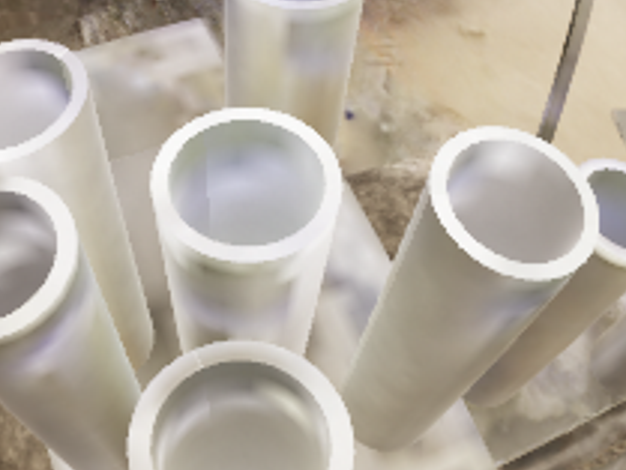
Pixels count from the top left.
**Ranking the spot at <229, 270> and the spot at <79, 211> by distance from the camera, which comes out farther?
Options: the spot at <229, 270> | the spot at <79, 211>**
the spot at <79, 211>

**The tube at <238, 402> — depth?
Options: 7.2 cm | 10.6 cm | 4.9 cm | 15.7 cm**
15.7 cm

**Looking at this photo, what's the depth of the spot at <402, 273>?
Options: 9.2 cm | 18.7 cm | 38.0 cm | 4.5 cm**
18.7 cm

